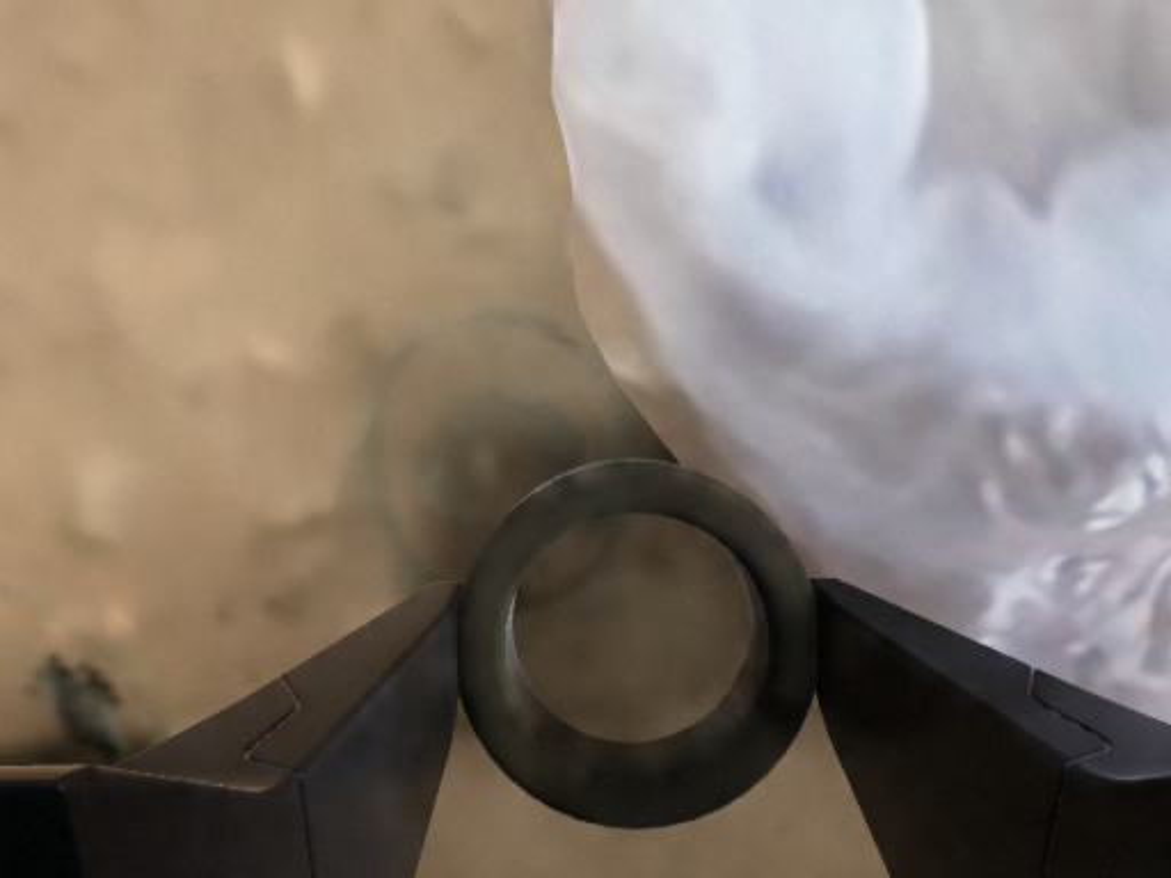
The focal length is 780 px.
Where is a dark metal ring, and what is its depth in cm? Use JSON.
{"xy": [536, 744], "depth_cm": 10.3}
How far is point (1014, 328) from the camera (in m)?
0.105
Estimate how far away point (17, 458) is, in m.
0.160
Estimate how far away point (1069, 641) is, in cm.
13.1
